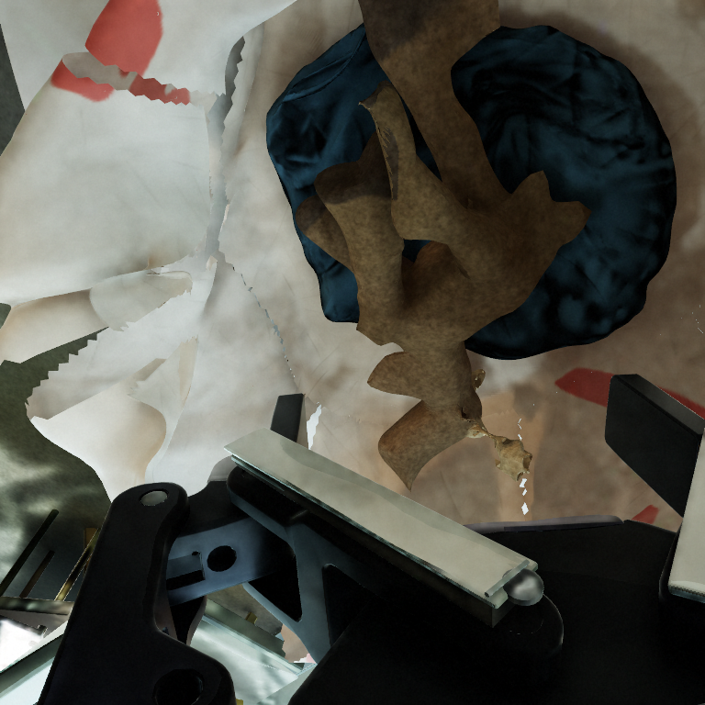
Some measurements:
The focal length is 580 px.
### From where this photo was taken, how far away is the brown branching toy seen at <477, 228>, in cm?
Maybe 25.4 cm.

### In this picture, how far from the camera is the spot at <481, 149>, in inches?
It's 10.6 in away.

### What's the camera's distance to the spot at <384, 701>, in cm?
7.0 cm.

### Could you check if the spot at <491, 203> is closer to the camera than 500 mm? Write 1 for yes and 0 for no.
1

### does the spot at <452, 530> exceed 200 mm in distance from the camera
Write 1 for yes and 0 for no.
0

